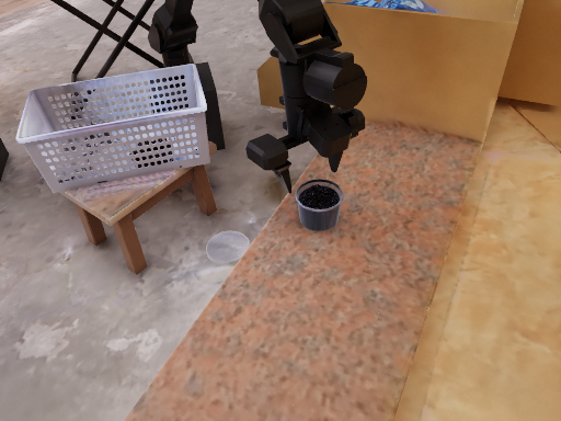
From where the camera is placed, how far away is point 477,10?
37.56 inches

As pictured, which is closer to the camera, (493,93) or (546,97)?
(493,93)

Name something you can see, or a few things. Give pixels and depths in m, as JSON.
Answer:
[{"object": "rubber bands", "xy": [309, 195], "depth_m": 0.773}, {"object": "clear cup", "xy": [313, 223], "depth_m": 0.766}, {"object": "black folding stool", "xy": [70, 9], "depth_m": 1.050}, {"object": "clear lid", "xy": [228, 245], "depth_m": 0.867}, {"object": "white basket", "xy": [44, 140], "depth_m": 0.694}, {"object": "brown wooden stool", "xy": [112, 203], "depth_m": 0.733}]

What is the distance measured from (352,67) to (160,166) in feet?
1.213

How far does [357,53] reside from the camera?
0.920 meters

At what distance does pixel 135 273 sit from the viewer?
830 mm

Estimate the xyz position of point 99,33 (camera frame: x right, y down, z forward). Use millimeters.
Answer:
(-523, -510, 1343)

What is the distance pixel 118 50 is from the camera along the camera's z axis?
3.722 feet

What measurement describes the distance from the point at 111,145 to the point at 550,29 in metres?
0.878

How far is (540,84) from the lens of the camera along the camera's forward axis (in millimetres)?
1016

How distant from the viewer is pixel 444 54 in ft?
2.785

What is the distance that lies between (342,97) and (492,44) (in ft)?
1.288

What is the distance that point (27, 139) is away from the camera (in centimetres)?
68.2

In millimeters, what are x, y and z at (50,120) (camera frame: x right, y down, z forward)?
(-408, -161, 829)

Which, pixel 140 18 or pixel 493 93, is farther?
pixel 140 18

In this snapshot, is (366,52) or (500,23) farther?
(366,52)

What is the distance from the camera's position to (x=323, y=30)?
62.3 cm

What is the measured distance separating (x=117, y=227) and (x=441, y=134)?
2.158 ft
